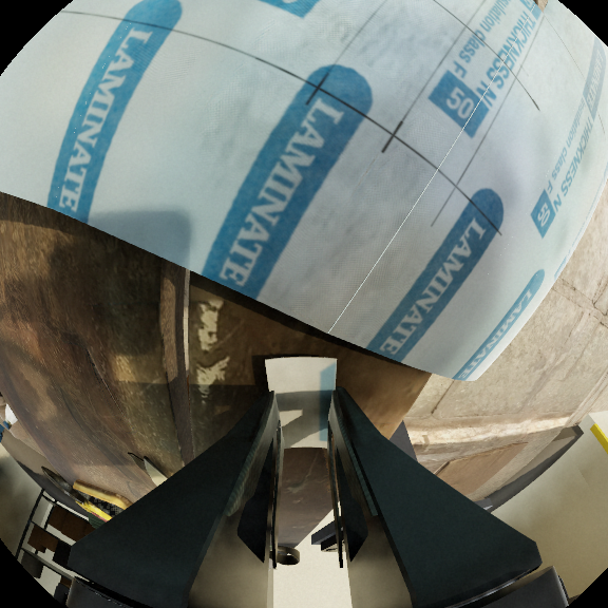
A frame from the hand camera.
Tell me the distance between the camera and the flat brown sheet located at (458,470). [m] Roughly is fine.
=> 1.01 metres
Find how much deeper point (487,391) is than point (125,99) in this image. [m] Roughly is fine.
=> 0.84 metres
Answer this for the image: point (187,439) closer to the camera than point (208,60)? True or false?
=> false
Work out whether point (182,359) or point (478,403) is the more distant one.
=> point (478,403)
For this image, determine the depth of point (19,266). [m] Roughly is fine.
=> 0.07 metres
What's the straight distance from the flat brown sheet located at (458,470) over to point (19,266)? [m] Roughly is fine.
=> 1.54 metres
